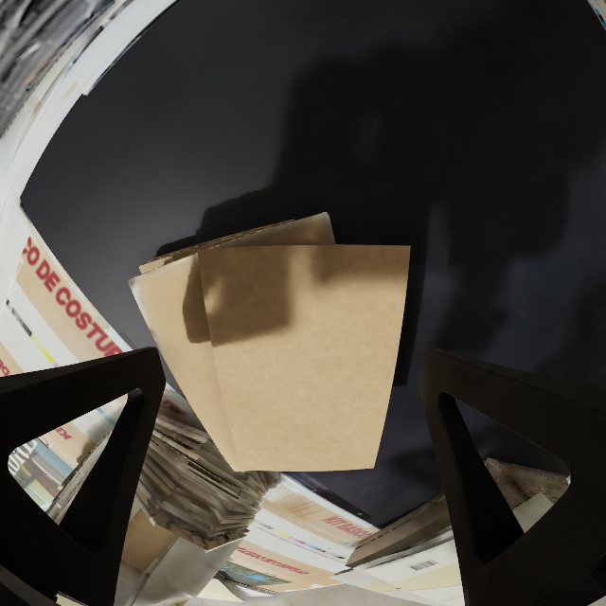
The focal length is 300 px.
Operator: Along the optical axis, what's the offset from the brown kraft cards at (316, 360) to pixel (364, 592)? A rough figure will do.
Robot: ~8 inches
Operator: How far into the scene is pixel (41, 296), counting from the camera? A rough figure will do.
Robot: ~5 inches
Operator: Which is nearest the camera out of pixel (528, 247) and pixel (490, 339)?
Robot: Pixel (528, 247)
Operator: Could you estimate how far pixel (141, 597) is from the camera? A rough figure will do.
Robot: ~4 inches
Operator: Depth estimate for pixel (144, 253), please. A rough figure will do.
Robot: ~5 inches
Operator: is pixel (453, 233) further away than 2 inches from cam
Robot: Yep
